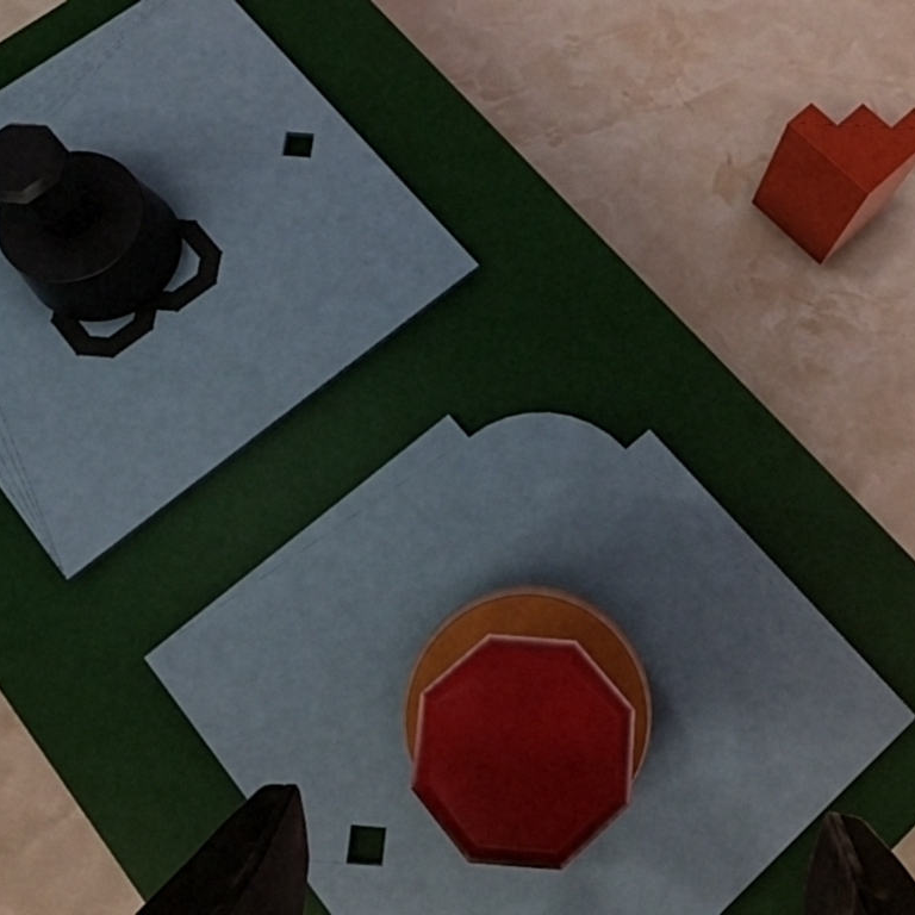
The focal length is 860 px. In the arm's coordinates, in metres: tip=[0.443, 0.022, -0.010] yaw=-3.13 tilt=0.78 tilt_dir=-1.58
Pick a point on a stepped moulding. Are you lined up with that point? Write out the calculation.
Stepped moulding: at (848, 172)
Where the gripper would land if lowered straight down: (544, 778)
Error right in the image ≈ 0.100 m
Error up in the image ≈ 0.203 m
Image right, in the arm's axes = (cos(yaw), sin(yaw)) = (cos(-3.13), sin(-3.13)) = (-1.000, -0.012)
Image up, in the arm's axes = (-sin(yaw), cos(yaw)) = (0.012, -1.000)
Move = error right × image right + error up × image up = 0.100 × (-1.000, -0.012) + 0.203 × (0.012, -1.000) = (-0.098, -0.204) m
Goal = tip + move = (0.443, 0.022) + (-0.098, -0.204) = (0.345, -0.182) m
Distance to move = √((-0.098)² + (-0.204)²) = 0.226 m
Lined up (within 0.02 m)? 0.226 ≥ 0.02, so no
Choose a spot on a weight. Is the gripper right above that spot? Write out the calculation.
Weight: at (63, 200)
Where the gripper would land if lowered straight down: (544, 778)
Error right in the image ≈ -0.128 m
Error up in the image ≈ 0.127 m
Image right, in the arm's axes = (cos(yaw), sin(yaw)) = (cos(-3.13), sin(-3.13)) = (-1.000, -0.012)
Image up, in the arm's axes = (-sin(yaw), cos(yaw)) = (0.012, -1.000)
Move = error right × image right + error up × image up = -0.128 × (-1.000, -0.012) + 0.127 × (0.012, -1.000) = (0.130, -0.125) m
Goal = tip + move = (0.443, 0.022) + (0.130, -0.125) = (0.573, -0.103) m
Distance to move = √(0.130² + (-0.125)²) = 0.180 m
Lined up (within 0.02 m)? 0.180 ≥ 0.02, so no
